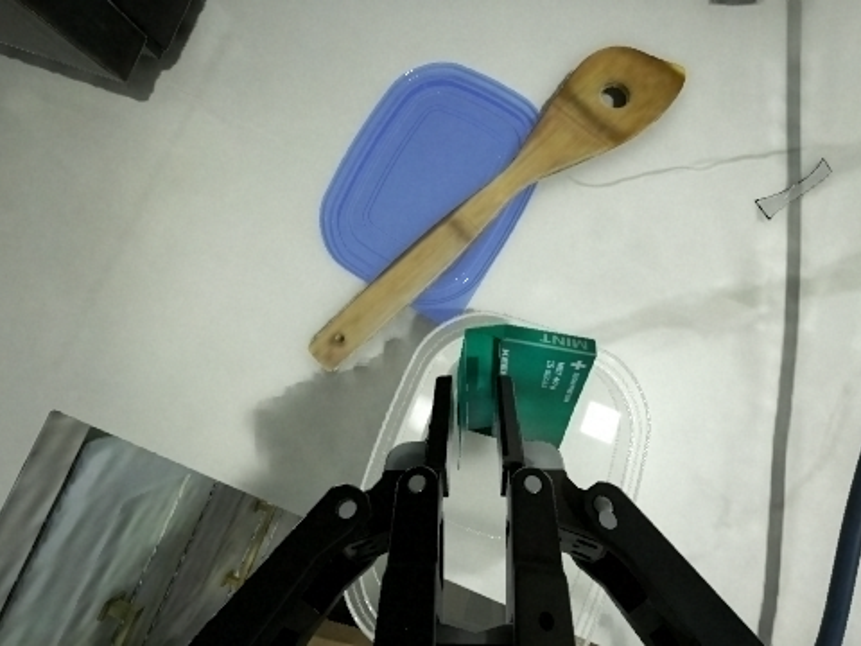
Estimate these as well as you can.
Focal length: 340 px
Operator: Determine the left-right offset of the blue lunchbox lid seen at (388, 201) from the fingertips.
(A) left: 2 inches
(B) right: 2 inches
Robot: (A)
Operator: Lateral shift needed to align the end effector with the wooden spatula seen at (564, 133)?
(A) right: 2 inches
(B) left: 2 inches
Robot: (A)
Operator: How far is point (43, 286) displaced sideways from the gripper fingers?
(A) left: 11 inches
(B) right: 11 inches
Robot: (A)
Operator: What's the depth to the wooden spatula seen at (564, 133)?
(A) 9 inches
(B) 18 inches
Robot: (A)
Operator: Euclidean distance, fingertips → point (488, 212)?
(A) 2 inches
(B) 5 inches
Robot: (B)
